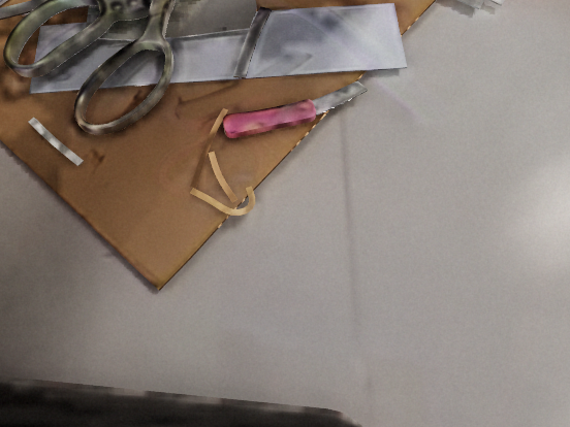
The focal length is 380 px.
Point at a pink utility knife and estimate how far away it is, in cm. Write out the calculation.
Pixel: (263, 121)
Edges: (224, 129), (361, 94)
Apparent span = √((361 − 224)² + (129 − 94)²) = 141 px
Physical span ≈ 10.8 cm
Distance = focal length × physical span / apparent span = 380 × 10.8 / 141 = 29.1 cm
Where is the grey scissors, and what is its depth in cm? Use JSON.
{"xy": [131, 4], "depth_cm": 29.9}
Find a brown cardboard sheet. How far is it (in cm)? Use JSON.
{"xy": [156, 203], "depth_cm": 26.3}
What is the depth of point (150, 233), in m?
0.256
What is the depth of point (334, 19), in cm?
31.7
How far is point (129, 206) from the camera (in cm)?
26.2
